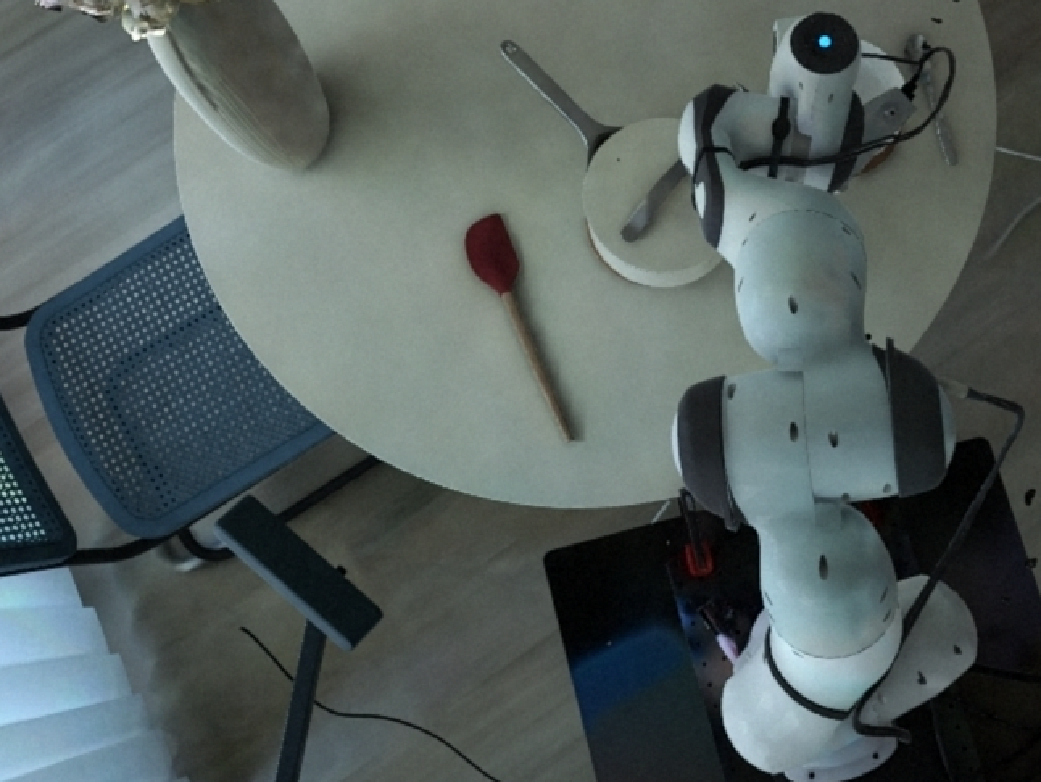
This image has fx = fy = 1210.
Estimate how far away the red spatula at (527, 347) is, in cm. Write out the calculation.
Physical size ≈ 31.8 cm
Edge pixels: (477, 221), (565, 441)
Size in pixels = √((565 − 477)² + (441 − 221)²) = 237 px
Depth = focal length × physical size ÷ size in pixels = 1210 × 31.8 ÷ 237 = 162.4 cm
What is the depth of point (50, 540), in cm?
165.8
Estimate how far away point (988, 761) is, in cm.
148.9
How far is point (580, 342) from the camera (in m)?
1.60
